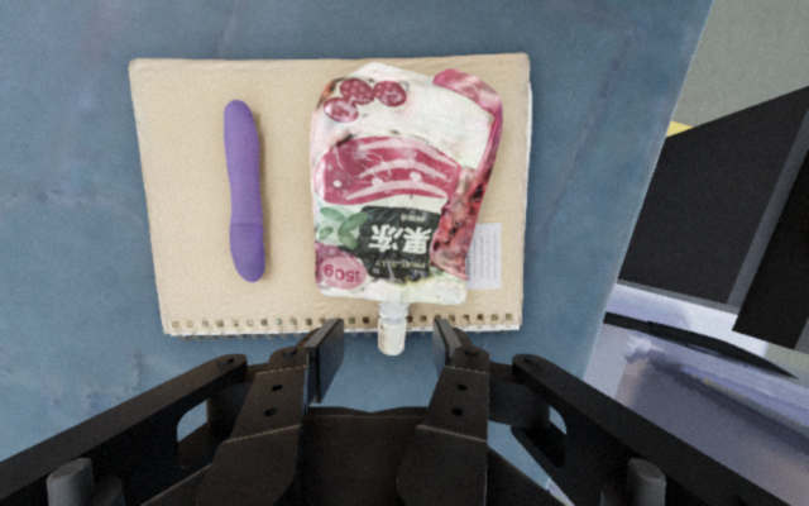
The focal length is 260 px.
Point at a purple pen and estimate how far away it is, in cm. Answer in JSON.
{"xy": [237, 110], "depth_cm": 13.0}
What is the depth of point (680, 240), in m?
0.208
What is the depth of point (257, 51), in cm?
15.9
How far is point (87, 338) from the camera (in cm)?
17.6
